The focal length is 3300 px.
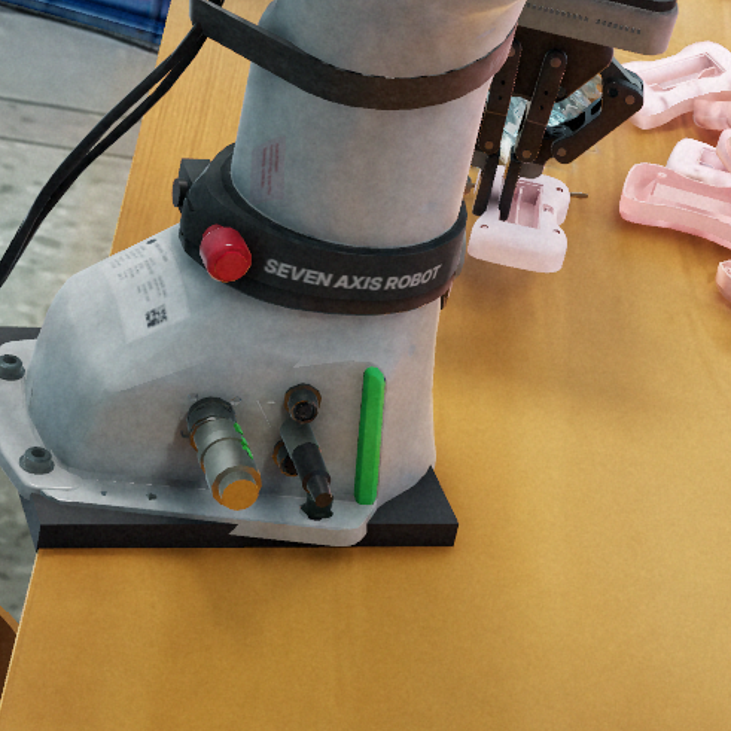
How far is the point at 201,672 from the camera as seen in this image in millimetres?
1467

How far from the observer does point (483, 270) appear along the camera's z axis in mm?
1824

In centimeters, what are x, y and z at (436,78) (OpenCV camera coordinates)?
(3.2, -12.7, 146.2)

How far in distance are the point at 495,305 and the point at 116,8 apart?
1894 millimetres

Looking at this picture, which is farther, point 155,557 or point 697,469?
point 697,469

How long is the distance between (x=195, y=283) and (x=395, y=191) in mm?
108

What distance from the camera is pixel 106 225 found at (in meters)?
3.270

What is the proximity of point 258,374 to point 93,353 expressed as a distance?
0.256ft

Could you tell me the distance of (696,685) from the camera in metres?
1.527

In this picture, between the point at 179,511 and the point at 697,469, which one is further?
the point at 697,469

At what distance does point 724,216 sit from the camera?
74.61 inches

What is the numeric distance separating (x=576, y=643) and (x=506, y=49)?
0.279 metres

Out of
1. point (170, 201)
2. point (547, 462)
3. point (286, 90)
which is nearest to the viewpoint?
point (286, 90)

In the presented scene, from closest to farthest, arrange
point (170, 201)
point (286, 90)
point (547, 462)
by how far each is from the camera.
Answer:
point (286, 90), point (547, 462), point (170, 201)

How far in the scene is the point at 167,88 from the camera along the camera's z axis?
1.531 m

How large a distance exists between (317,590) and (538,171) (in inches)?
13.69

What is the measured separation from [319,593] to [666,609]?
6.70 inches

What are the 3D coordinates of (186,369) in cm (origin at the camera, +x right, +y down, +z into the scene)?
(-8.2, 0.2, 152.8)

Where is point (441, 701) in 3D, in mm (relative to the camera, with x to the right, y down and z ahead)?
(34, 151, 1481)

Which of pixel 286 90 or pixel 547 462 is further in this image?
pixel 547 462

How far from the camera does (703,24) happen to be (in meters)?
2.158

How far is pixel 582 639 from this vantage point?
154.2cm

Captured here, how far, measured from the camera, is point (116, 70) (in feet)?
11.676
